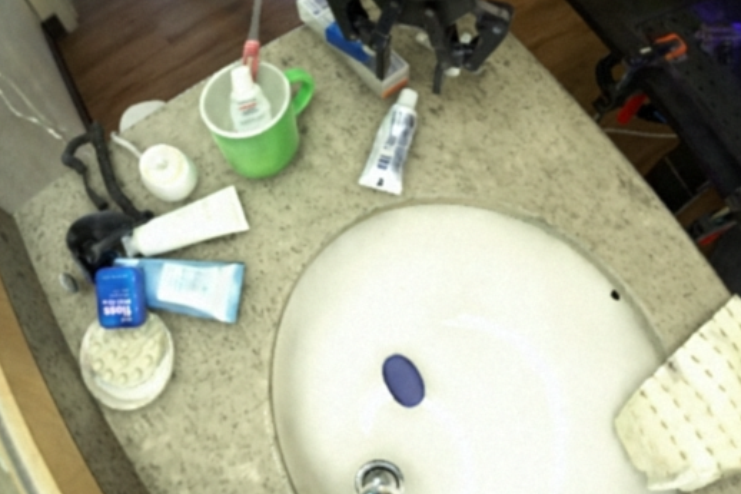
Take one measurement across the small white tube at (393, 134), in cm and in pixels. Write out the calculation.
True size ≈ 8.2 cm
Edges: (379, 188), (402, 104)
Apparent size = √((402 − 379)² + (188 − 104)²) = 87 px
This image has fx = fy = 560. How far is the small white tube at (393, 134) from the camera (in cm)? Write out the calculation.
Depth = focal length × true size / apparent size = 560 × 8.2 / 87 = 52.8 cm
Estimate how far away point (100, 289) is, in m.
0.427
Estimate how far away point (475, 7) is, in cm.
35.7
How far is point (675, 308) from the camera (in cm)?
49.1
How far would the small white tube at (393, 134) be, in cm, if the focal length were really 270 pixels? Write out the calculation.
Depth = focal length × true size / apparent size = 270 × 8.2 / 87 = 25.4 cm
